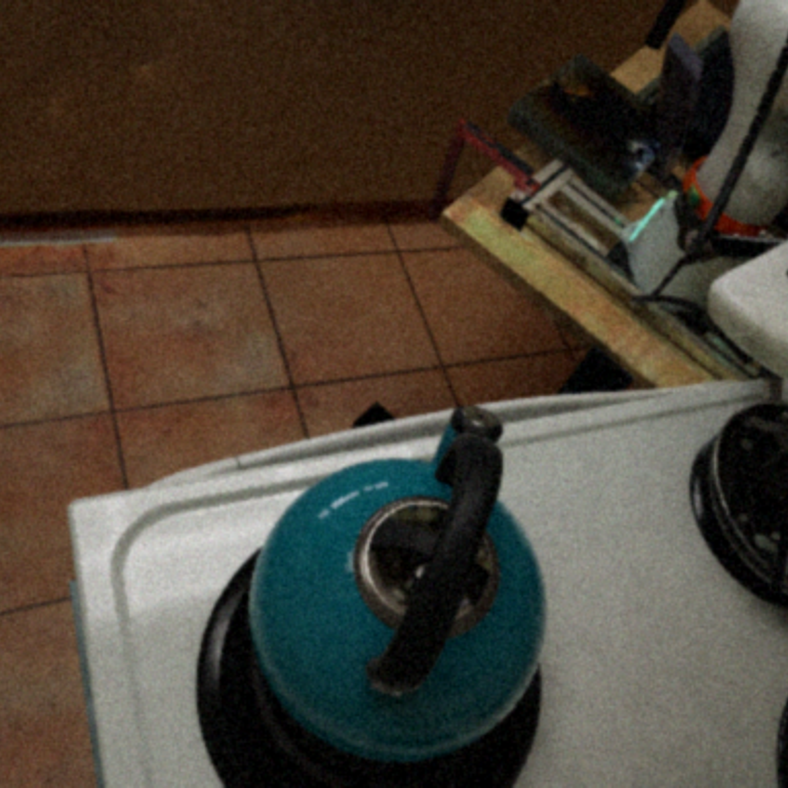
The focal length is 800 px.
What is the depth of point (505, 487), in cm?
69.0
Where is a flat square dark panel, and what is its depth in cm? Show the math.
Location: (571, 111)
Edges: (539, 84), (648, 166)
Span in pixels = √((648 − 539)² + (166 − 84)²) = 136 px
Physical span ≈ 20.3 cm
Distance from the camera = focal length × physical span ÷ span in pixels = 800 × 20.3 ÷ 136 = 119.4 cm
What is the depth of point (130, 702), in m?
0.509
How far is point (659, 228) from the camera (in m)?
1.045
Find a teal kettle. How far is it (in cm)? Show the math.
Location: (470, 676)
Edges: (357, 463), (439, 754)
Span in pixels = √((439 − 357)² + (754 − 463)²) = 302 px
Physical span ≈ 18.9 cm
Distance from the camera = focal length × physical span ÷ span in pixels = 800 × 18.9 ÷ 302 = 50.1 cm
